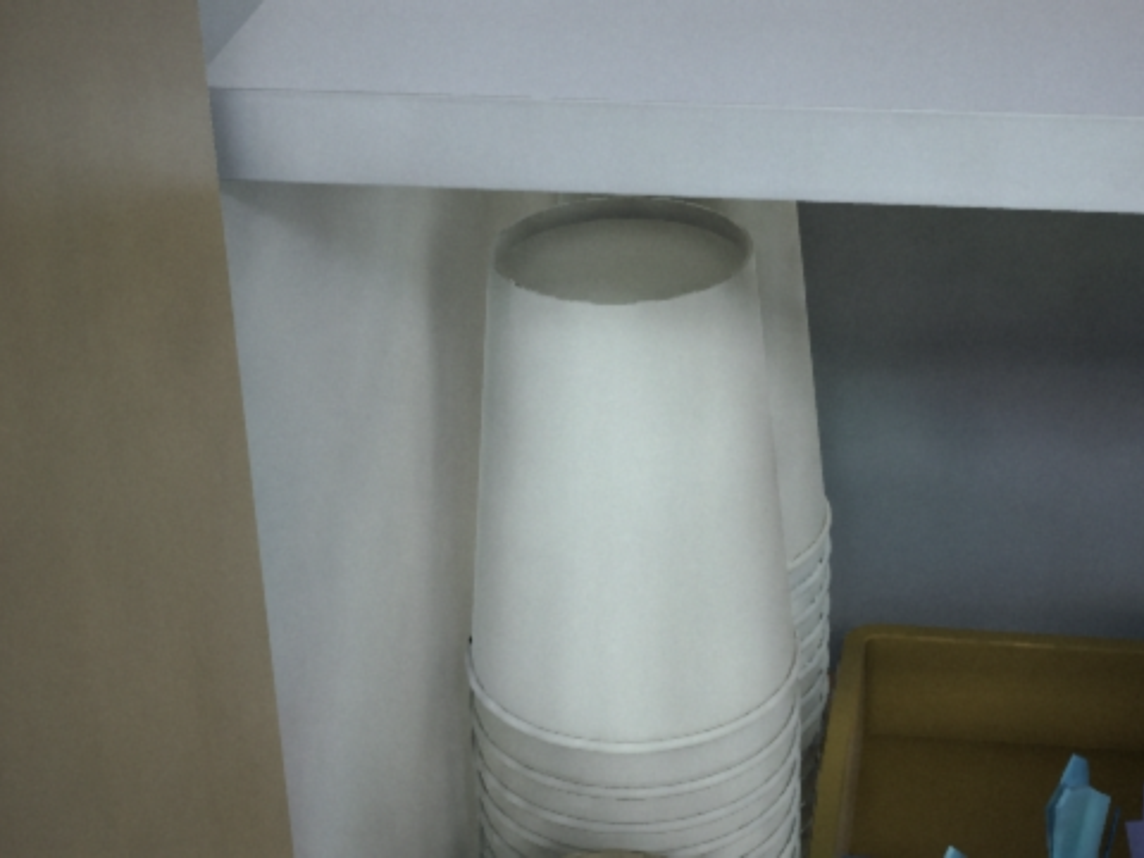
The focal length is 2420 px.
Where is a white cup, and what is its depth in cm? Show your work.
Position in the image: (630, 358)
Edges: (479, 474), (776, 474)
Size in the image = 776 − 479 = 297 px
Physical size ≈ 6.6 cm
Depth = focal length × physical size / size in the image = 2420 × 6.6 / 297 = 53.8 cm
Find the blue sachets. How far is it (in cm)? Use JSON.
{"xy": [1071, 828], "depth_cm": 56.4}
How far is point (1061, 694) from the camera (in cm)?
70.7
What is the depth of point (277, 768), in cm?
40.8
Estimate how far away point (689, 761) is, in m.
0.542
